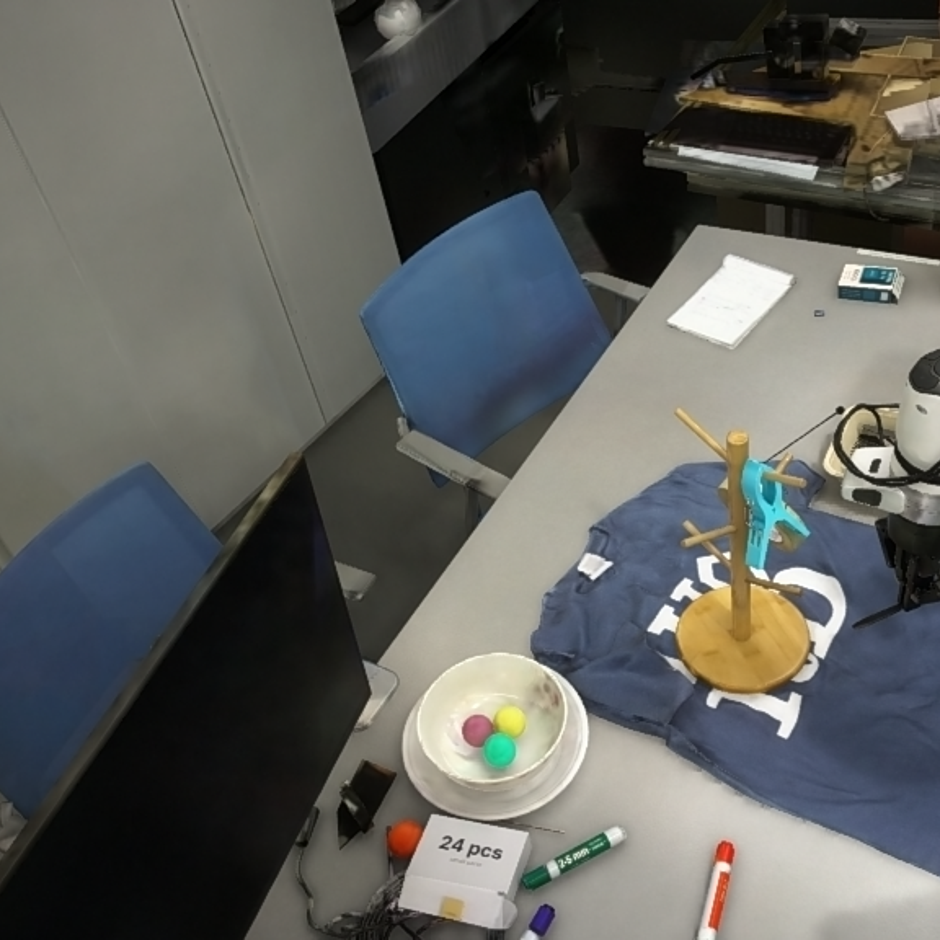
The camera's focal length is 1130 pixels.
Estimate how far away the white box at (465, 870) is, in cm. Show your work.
Real size ≈ 10.9 cm
Opposite edges: (455, 920), (476, 822)
Apparent size = √((476 - 455)² + (920 - 822)²) = 100 px
Distance = focal length × real size / apparent size = 1130 × 10.9 / 100 = 123.2 cm
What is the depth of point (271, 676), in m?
1.046
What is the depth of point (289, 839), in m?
1.142
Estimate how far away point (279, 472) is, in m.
1.011
